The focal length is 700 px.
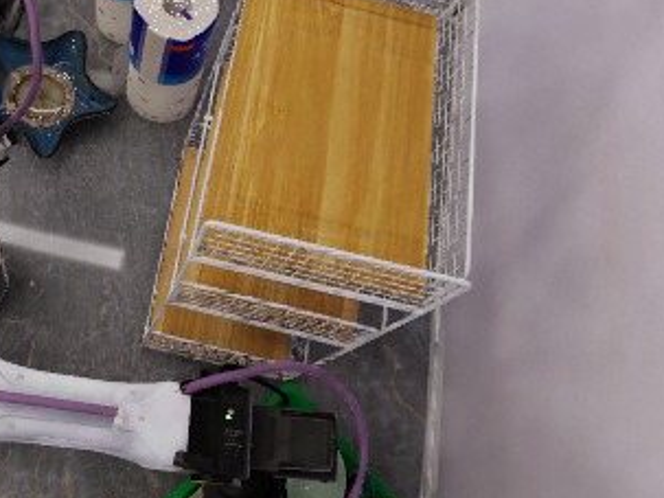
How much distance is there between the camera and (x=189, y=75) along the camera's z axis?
0.913 meters

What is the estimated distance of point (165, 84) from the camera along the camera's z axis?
912mm

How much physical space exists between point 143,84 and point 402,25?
1.355ft

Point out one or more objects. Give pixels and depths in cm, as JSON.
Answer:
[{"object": "blue wrapped paper roll", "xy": [176, 18], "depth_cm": 83.1}, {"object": "white wire shelf", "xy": [351, 343], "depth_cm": 74.0}]

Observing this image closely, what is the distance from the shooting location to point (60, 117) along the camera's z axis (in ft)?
3.153

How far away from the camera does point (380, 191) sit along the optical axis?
621 millimetres

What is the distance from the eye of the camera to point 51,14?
3.340 feet

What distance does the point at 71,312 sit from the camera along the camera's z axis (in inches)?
35.27

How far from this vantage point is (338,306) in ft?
2.465

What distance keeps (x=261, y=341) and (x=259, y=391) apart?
0.064 meters

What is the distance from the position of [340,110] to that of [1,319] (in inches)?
21.07

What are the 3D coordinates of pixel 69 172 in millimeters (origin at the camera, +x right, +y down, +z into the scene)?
(-377, -107, 951)

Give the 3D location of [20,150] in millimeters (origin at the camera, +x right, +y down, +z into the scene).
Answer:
(-446, -138, 936)

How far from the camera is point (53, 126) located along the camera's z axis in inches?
37.45

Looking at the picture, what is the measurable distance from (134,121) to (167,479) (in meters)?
0.494
